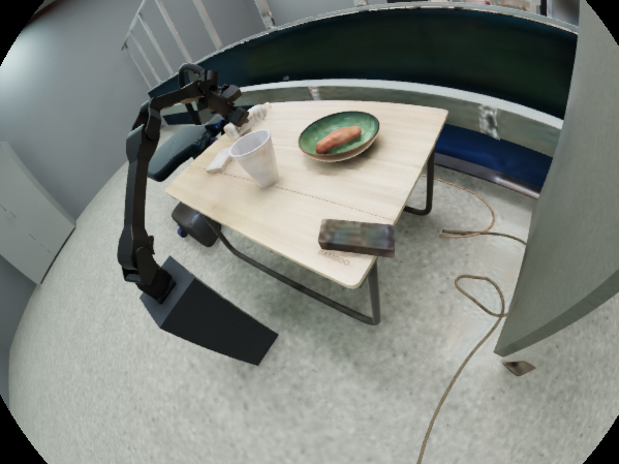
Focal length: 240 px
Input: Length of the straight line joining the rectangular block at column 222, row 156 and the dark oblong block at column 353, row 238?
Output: approx 56.3 centimetres
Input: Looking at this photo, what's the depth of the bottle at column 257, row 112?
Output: About 84.1 centimetres from the camera.
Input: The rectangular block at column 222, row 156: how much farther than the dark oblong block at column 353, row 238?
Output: I'd say 35.5 centimetres.
